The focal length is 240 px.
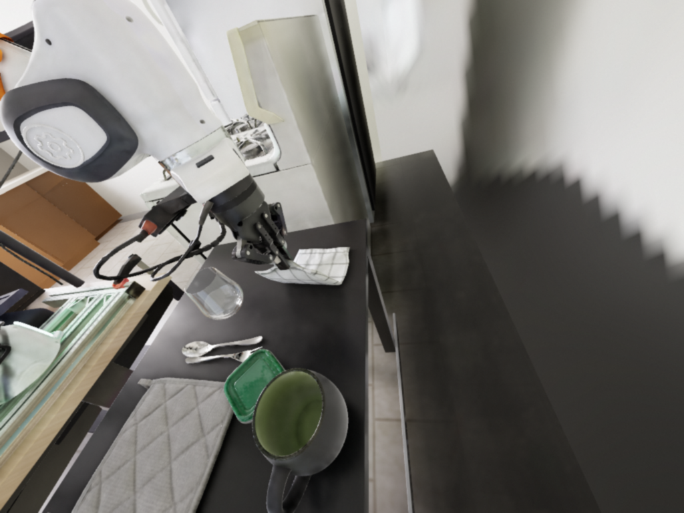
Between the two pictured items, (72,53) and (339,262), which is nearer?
(72,53)

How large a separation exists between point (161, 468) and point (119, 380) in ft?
1.383

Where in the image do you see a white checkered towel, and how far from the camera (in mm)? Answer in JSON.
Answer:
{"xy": [309, 272], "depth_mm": 426}

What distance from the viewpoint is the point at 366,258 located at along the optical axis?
0.551 meters

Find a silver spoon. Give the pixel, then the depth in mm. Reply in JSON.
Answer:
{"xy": [192, 349], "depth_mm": 492}

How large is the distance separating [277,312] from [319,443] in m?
0.296

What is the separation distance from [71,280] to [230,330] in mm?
769

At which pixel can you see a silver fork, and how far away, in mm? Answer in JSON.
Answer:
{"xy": [242, 358], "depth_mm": 450}

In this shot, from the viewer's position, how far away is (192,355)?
0.481m

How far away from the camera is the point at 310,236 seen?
66.3cm

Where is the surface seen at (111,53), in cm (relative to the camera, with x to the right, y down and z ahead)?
(-19.7, -17.4, 20.3)

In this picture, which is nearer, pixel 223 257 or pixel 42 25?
pixel 42 25

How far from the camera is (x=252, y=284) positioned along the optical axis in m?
0.591

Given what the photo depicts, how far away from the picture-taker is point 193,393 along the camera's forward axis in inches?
16.59

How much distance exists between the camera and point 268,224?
1.240 ft

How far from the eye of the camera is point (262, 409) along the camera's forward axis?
29.1 centimetres

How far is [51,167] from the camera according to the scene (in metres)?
0.235

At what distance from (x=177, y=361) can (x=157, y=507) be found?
0.756 ft

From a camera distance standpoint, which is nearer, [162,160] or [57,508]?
[162,160]

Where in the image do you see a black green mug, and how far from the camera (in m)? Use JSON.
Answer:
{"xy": [294, 400], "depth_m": 0.348}

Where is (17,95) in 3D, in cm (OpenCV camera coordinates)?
(-28.0, -13.9, 20.5)

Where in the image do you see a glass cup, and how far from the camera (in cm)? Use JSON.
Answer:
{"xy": [217, 304], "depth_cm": 48.0}
